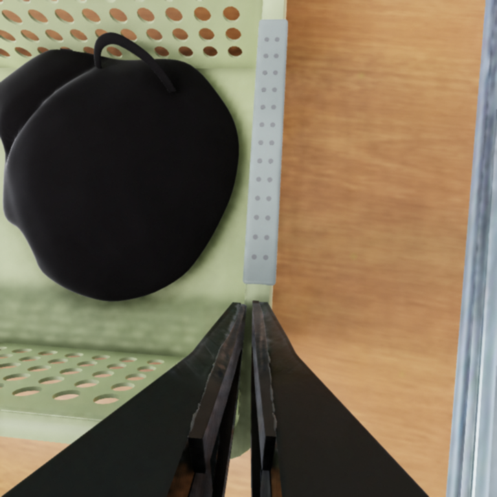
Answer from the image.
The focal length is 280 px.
Distance, please: fingertips to the black cloth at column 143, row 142. Report lengths in centimetres. Just the number.
11.5
